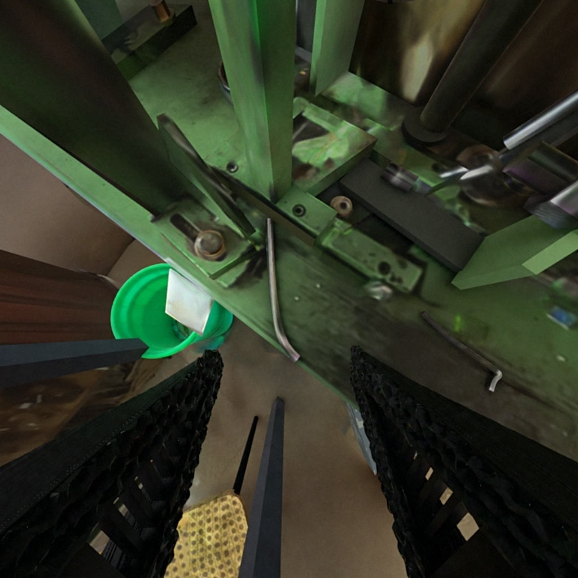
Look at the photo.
how far till the fingertips are even with the dark grey pipe
[A] 12.1 cm
[B] 17.7 cm
[C] 25.8 cm
Answer:
A
In which direction and by how much should the end effector translate sideways to align with the white paper slip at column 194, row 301?
[A] right 8.9 cm
[B] left 8.9 cm
Answer:
B
How far must you still advance to be level with the thin bent metal rod at column 494, row 381?
[A] 4.0 cm
[B] 2.3 cm
Answer:
B
The white paper slip — how far ahead of the fingertips along the approach axis?
[A] 8.5 cm
[B] 26.8 cm
[C] 15.1 cm
[D] 47.5 cm
Answer:
A
What movement along the gripper's own three axes takes its tips to the green machine at column 73, row 81?
[A] left 9.8 cm; up 12.7 cm; forward 4.4 cm
[B] right 9.8 cm; down 12.7 cm; forward 4.4 cm
[C] right 9.8 cm; up 12.7 cm; forward 4.4 cm
[D] left 9.8 cm; down 12.7 cm; forward 4.4 cm
Answer:
A
Could you work out the full three-part move from my fingertips to the surface at column 231, row 55?
[A] left 2.2 cm; down 13.3 cm; forward 3.9 cm
[B] right 2.2 cm; up 13.3 cm; forward 3.9 cm
[C] right 2.2 cm; down 13.3 cm; forward 3.9 cm
[D] left 2.2 cm; up 13.3 cm; forward 3.9 cm
Answer:
D
Please identify which of the thin metal rod at column 289, row 353 and the surface at column 538, row 408 is closest to the gripper fingertips.
[A] the thin metal rod at column 289, row 353
[B] the surface at column 538, row 408
Answer:
A
my fingertips and the surface at column 7, row 58: how far apart?
[A] 9.6 cm
[B] 16.7 cm
Answer:
B
